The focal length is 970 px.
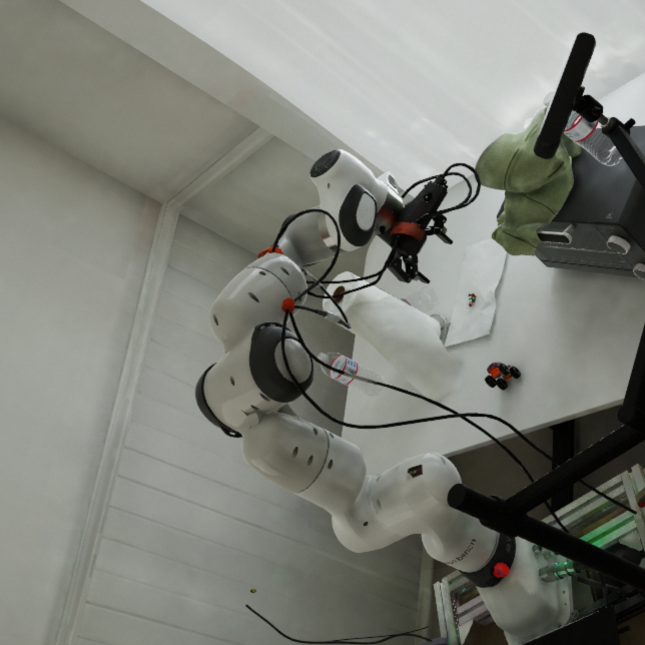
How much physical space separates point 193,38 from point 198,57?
5.7 centimetres

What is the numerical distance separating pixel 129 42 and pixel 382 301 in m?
0.877

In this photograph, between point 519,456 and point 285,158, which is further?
point 519,456

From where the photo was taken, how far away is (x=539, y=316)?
2.105 m

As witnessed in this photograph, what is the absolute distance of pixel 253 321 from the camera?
4.796 feet

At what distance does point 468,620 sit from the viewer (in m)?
1.832

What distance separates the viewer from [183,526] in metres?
2.662

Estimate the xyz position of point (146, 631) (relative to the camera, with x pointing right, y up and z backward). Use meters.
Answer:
(-0.460, -0.808, -2.490)

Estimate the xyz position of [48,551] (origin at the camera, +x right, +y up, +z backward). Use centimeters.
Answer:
(-68.7, -57.4, -239.9)

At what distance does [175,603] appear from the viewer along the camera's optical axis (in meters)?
2.569

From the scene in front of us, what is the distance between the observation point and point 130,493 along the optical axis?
2594mm

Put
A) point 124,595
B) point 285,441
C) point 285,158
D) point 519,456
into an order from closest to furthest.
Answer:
point 285,441 → point 124,595 → point 285,158 → point 519,456

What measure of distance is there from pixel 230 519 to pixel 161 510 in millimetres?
226

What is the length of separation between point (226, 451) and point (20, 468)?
0.630m

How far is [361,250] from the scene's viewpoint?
3067mm

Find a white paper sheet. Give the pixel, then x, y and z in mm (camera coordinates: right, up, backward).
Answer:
(481, 271), at (380, 120, -2333)

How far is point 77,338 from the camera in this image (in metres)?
2.649

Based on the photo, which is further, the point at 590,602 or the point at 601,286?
the point at 601,286
